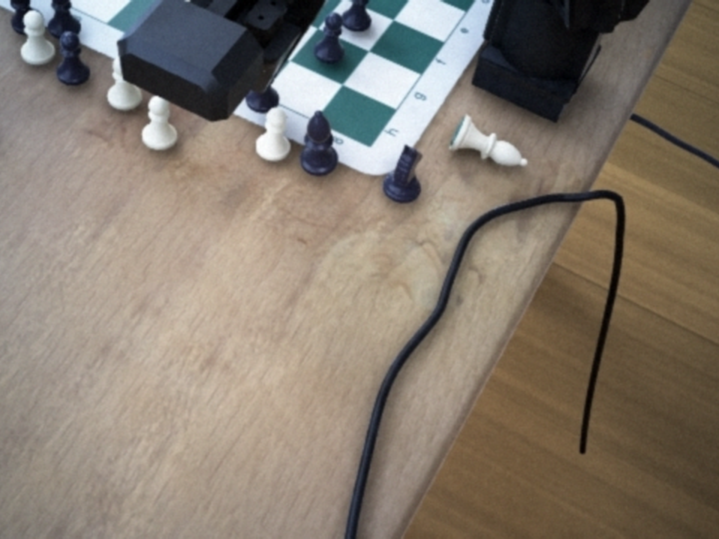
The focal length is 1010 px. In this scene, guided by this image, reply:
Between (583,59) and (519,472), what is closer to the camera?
(583,59)

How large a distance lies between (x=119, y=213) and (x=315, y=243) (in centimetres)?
11.1

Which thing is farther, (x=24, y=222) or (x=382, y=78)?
(x=382, y=78)

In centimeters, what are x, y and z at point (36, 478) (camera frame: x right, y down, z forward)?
(-15.0, 9.7, 46.2)

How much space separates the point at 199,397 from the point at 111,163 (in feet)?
0.532

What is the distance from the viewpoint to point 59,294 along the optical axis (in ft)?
1.715

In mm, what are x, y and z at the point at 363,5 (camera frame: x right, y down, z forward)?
(2, -173, 660)

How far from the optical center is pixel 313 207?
0.583m

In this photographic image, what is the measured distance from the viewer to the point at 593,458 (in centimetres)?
137.4

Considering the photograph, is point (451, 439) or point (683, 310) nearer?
point (451, 439)

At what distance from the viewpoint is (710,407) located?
1451mm

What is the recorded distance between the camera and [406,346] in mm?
529

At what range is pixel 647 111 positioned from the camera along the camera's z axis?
1805 millimetres

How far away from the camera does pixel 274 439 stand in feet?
1.615

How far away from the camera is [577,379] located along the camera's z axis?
1446 mm

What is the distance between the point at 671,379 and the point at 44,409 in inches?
45.67

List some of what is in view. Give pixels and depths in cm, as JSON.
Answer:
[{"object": "black cable", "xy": [596, 361], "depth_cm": 75.7}, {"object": "dark blue pawn", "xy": [327, 50], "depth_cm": 64.6}, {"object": "white pawn", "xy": [33, 53], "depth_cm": 61.2}, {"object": "dark blue bishop", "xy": [327, 157], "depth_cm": 59.1}, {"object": "dark blue knight", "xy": [399, 183], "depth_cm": 58.5}]

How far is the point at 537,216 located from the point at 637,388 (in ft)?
3.012
